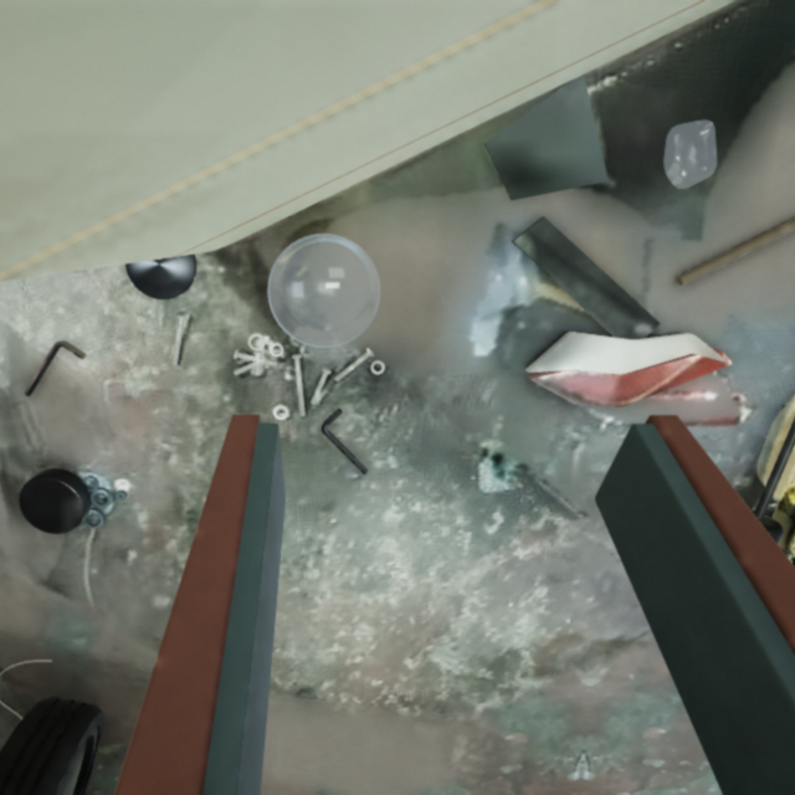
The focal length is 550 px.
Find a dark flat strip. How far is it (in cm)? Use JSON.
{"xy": [601, 287], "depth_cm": 36.4}
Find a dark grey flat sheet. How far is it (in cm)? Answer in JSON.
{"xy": [572, 153], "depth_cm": 34.3}
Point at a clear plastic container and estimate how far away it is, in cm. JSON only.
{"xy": [327, 283], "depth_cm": 36.6}
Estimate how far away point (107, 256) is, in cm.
15.3
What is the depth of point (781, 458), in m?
0.383
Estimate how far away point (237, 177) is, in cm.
12.6
